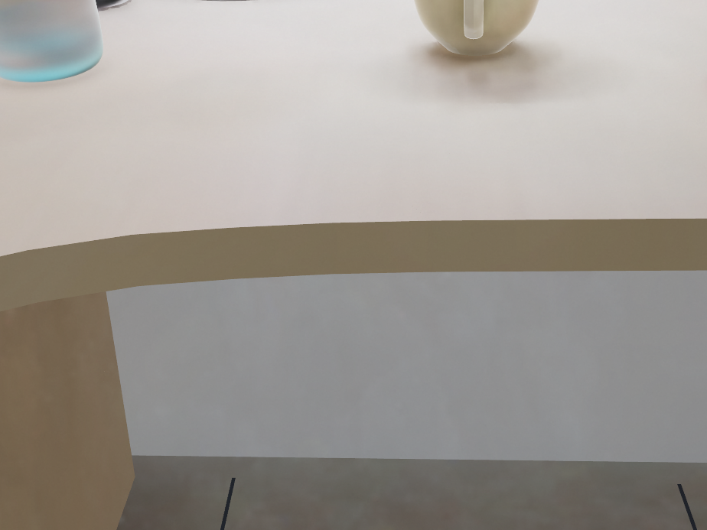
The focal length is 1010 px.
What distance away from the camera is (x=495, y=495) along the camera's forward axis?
1.360 m

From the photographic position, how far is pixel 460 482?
4.538 ft

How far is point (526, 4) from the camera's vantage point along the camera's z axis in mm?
599

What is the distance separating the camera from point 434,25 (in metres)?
0.611

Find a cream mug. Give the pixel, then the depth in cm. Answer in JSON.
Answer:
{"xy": [461, 14], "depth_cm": 59.4}

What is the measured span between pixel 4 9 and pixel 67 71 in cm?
4.9

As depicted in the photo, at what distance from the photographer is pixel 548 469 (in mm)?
1402

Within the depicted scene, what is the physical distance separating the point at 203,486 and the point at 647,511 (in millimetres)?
589

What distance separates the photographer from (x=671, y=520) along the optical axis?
131.3cm

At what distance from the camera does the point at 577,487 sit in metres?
1.370

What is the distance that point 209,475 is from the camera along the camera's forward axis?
1408 mm

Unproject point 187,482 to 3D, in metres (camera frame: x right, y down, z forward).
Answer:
(-0.227, 0.297, 1.397)

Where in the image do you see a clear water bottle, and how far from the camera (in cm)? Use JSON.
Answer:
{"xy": [15, 17], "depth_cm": 57.7}

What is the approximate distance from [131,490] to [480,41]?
97.0 cm

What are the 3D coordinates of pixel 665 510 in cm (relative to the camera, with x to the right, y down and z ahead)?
(40.3, 31.7, 132.9)

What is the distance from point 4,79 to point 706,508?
107.5 cm
